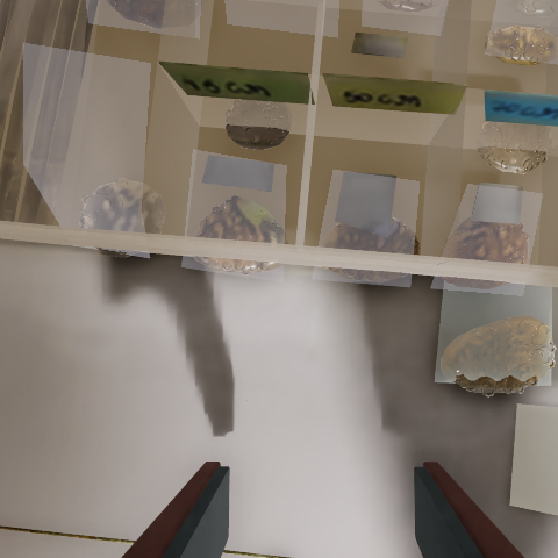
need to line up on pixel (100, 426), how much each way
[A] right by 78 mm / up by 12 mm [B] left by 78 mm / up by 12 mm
B
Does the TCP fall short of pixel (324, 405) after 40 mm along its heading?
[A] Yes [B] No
B
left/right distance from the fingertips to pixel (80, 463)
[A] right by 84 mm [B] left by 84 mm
B
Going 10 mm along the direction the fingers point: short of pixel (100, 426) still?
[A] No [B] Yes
B
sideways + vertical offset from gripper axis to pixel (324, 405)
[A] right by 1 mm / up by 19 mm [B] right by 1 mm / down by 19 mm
A
